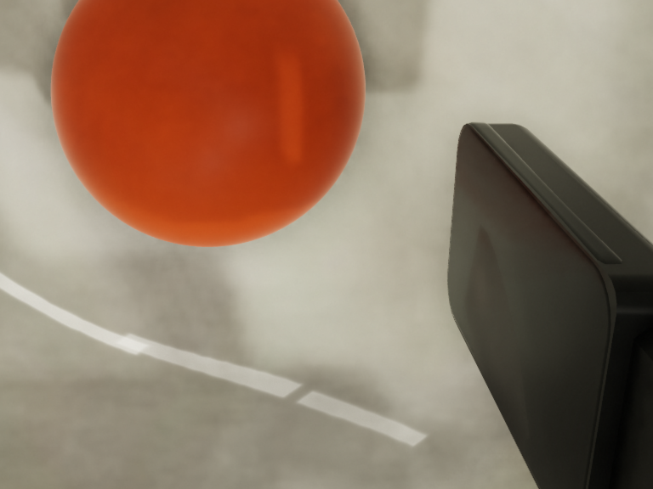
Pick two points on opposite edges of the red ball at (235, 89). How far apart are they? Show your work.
Actual span ≈ 3.7 cm
Endpoints: (51, 89), (365, 89)
Span in pixels = 365 - 51 = 314 px
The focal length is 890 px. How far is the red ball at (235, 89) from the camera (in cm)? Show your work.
Distance from the camera = focal length * actual span / span in pixels = 890 * 3.7 / 314 = 10.5 cm
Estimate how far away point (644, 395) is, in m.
0.057
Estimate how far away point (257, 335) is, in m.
0.140
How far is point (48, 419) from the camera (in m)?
0.135
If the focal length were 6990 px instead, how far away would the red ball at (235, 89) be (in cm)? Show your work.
Distance from the camera = focal length * actual span / span in pixels = 6990 * 3.7 / 314 = 82.4 cm
